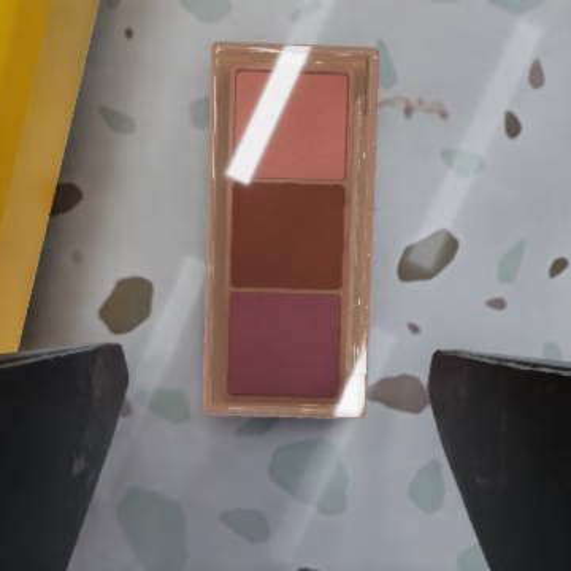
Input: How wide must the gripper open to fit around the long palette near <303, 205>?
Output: 4.6 cm
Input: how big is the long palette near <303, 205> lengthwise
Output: 10.3 cm
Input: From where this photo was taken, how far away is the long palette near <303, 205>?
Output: 13.3 cm
